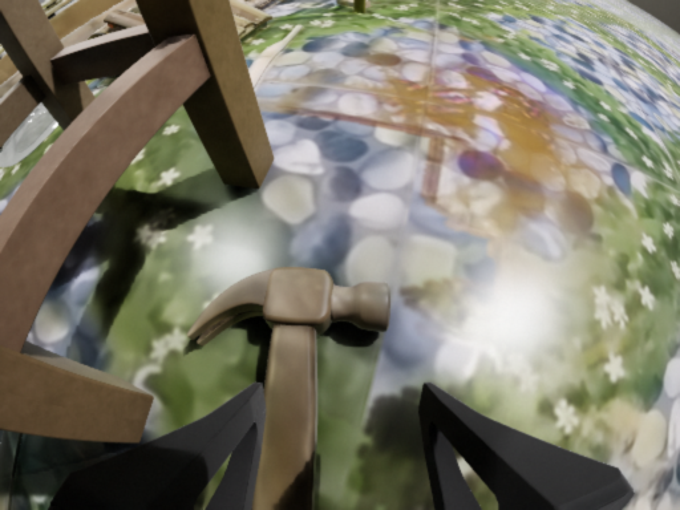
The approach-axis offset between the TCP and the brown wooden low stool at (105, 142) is 27mm.
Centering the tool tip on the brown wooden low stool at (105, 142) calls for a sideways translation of 98mm to the left.
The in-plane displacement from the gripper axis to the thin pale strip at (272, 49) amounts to 90mm to the left and 237mm up.
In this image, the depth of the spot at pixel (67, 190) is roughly 93mm.
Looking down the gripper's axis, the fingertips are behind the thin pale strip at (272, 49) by 356mm.
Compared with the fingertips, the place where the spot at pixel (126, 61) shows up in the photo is higher.
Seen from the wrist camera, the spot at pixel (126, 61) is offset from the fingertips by 149mm to the left.
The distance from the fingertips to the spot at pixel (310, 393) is 57mm.
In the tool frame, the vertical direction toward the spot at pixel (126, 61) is up.
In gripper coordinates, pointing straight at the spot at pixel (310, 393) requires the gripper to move down.
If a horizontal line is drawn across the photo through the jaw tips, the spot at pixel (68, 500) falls below it.
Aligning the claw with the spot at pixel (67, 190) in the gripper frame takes 106mm to the left and 76mm up.
